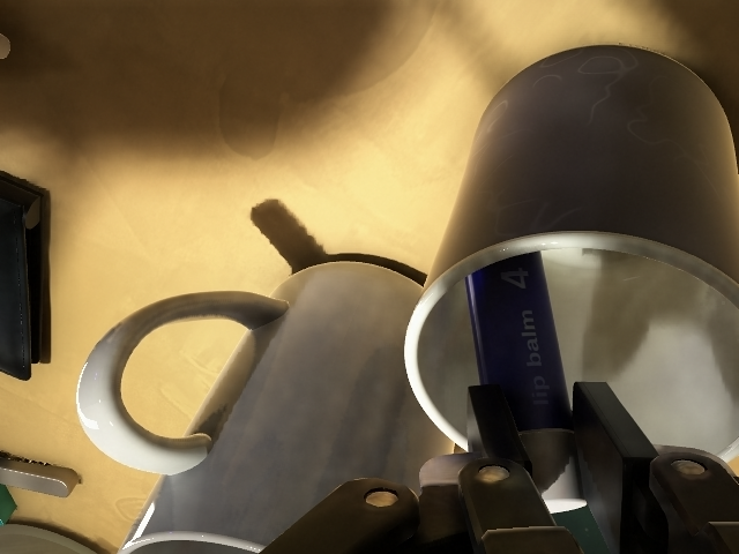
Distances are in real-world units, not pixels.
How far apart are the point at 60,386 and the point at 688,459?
13.35 inches

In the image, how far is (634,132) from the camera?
0.174m

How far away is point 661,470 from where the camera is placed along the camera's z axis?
120 mm

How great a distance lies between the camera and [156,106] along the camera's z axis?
26.4cm

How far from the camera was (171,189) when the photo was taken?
0.939 ft

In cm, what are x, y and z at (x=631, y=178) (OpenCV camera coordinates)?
(5.4, -2.0, 15.8)

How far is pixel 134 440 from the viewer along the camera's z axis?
0.658 feet

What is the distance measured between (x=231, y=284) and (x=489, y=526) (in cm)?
21.9

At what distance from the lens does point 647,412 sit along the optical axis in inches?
7.65

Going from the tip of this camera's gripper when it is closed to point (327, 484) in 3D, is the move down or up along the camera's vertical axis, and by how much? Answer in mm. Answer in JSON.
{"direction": "down", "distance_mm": 23}

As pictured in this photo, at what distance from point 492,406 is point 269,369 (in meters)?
0.099

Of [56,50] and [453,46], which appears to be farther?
[56,50]

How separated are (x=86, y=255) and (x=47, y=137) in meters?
0.056

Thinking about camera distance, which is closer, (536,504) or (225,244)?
(536,504)

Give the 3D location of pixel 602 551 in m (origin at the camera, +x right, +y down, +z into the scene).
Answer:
(0.096, 0.113, 0.318)

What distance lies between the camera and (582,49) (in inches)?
8.27

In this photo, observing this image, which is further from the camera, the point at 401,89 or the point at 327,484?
the point at 401,89

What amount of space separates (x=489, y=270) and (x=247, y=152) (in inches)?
4.74

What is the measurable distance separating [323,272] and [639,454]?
0.520 feet

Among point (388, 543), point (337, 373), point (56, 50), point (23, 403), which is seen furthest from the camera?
point (23, 403)

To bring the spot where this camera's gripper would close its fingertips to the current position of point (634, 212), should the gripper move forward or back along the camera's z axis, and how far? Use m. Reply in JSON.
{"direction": "back", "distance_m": 0.020}

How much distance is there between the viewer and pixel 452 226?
180mm

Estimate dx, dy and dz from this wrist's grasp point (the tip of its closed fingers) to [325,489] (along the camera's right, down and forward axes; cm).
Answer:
(-4.8, 2.4, 3.6)

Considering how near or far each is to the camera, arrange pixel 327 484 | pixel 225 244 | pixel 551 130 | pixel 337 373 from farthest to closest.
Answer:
pixel 225 244 → pixel 337 373 → pixel 327 484 → pixel 551 130

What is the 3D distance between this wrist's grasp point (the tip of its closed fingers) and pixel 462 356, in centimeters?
3.6

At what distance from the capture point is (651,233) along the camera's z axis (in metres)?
0.143

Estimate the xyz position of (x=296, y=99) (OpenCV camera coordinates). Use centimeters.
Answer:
(-2.4, -5.7, 24.8)
